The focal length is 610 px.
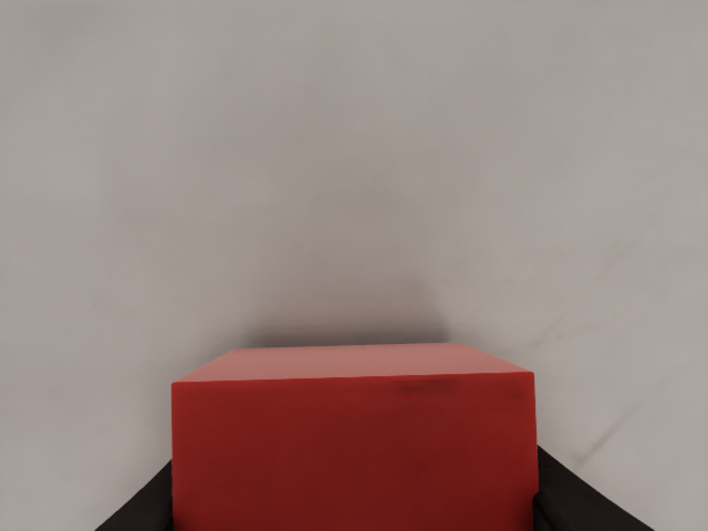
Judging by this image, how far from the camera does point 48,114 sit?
0.460ft

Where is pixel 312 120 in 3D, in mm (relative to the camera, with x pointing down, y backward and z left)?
(-34, -142, 10)

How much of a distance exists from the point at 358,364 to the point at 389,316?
0.04 meters

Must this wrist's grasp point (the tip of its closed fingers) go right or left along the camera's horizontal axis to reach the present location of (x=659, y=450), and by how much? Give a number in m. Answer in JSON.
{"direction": "right", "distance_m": 0.070}

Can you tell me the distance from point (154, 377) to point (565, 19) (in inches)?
4.97

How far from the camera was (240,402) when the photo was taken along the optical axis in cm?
8.4

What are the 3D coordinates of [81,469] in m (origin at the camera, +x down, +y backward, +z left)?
(0.045, -0.137, 0.061)

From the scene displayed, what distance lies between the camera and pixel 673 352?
14.2cm

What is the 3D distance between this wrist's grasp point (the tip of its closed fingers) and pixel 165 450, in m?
0.05

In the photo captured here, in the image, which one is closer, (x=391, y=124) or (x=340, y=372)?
(x=340, y=372)

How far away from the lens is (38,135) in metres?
0.14

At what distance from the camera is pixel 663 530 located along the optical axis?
139 mm

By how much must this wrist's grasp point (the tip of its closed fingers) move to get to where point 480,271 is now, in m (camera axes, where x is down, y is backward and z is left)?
(-0.038, -0.027, -0.029)

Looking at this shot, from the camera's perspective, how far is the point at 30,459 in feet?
0.45

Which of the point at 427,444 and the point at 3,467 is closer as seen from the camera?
the point at 427,444

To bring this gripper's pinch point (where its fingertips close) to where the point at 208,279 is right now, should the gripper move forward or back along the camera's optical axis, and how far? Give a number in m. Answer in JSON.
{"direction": "forward", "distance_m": 0.025}

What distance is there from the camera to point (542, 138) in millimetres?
143

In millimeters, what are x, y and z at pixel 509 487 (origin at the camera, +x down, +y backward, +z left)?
(30, -84, -21)

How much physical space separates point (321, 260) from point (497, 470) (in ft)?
0.23

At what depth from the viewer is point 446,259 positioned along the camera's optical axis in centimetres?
14.1

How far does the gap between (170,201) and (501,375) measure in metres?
0.09

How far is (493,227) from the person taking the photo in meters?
0.14

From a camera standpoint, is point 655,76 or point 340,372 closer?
point 340,372

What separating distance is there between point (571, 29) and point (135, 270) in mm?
116

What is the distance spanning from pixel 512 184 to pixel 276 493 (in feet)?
0.30
